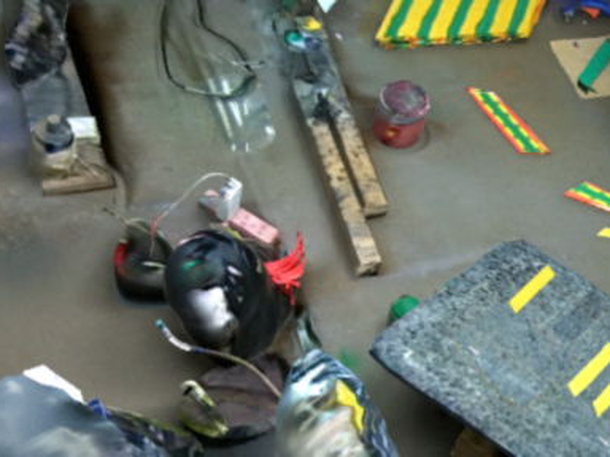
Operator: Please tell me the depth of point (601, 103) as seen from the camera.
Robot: Approximately 9.1 feet.
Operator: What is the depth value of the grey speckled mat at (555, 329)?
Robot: Approximately 7.6 feet.
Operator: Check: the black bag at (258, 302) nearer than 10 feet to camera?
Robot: Yes.
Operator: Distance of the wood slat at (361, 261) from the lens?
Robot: Approximately 7.8 feet.
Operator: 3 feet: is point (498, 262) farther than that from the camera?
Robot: Yes.
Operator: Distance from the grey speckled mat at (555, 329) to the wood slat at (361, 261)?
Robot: Approximately 1.1 feet.
